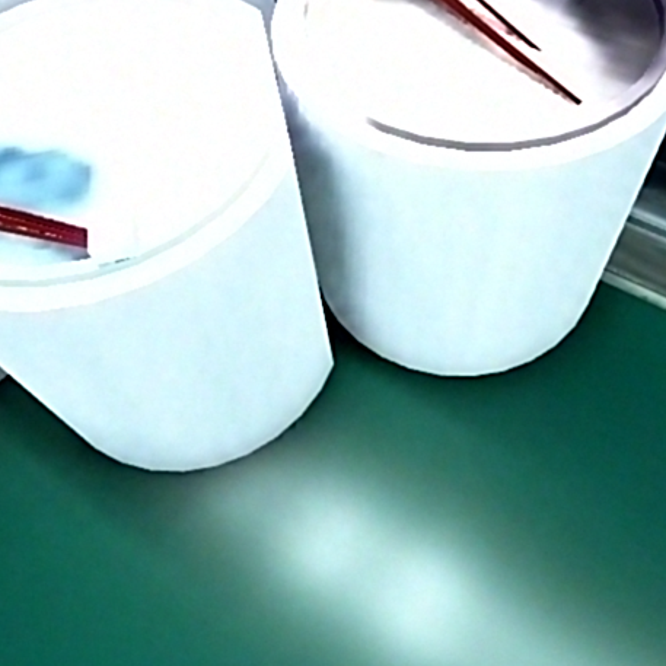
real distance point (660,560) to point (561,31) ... 10.8cm
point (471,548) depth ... 15.0cm
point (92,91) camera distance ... 11.4cm
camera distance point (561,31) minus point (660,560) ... -3.4cm
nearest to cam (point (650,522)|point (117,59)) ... point (117,59)
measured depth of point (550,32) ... 11.2cm
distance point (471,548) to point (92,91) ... 11.8cm
